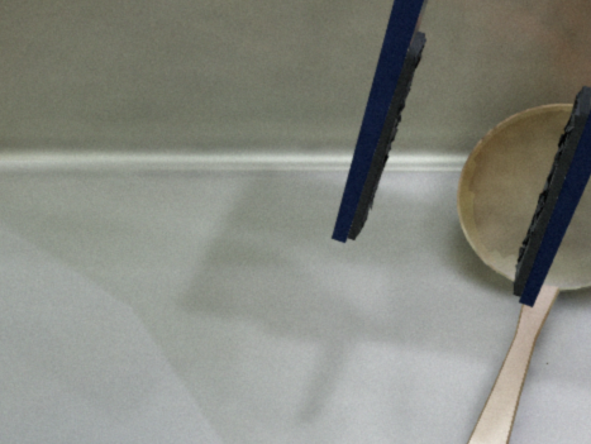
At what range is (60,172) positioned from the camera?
0.633 meters

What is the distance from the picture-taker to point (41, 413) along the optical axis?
0.498m

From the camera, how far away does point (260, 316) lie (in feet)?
1.817

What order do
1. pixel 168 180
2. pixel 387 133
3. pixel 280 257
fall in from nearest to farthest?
pixel 387 133 < pixel 280 257 < pixel 168 180

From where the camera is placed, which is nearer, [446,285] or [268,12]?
[446,285]

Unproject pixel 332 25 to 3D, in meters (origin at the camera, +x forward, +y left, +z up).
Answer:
(0.618, -0.013, 0.071)

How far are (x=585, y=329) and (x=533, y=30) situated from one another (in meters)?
0.126

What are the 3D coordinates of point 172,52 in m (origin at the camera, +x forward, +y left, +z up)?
(0.623, 0.045, 0.062)

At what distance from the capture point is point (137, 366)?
1.726ft

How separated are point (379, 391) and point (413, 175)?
0.452 feet

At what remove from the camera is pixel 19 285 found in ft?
1.854

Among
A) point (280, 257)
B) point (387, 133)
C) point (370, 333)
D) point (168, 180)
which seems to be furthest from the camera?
point (168, 180)

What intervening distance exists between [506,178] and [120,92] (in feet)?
0.479

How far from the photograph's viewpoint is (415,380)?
1.701 feet

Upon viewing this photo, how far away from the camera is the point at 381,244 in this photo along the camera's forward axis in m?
0.591

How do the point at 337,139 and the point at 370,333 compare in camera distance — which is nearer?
the point at 370,333

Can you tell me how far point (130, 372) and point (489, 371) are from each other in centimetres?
11.0

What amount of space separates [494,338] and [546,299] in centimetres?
2.4

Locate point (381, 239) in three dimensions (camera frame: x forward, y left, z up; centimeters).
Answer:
(59.4, -3.0, -0.6)

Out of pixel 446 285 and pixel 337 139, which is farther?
pixel 337 139

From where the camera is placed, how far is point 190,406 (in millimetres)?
505

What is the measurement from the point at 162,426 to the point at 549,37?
21.9 centimetres

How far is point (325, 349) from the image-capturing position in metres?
0.535
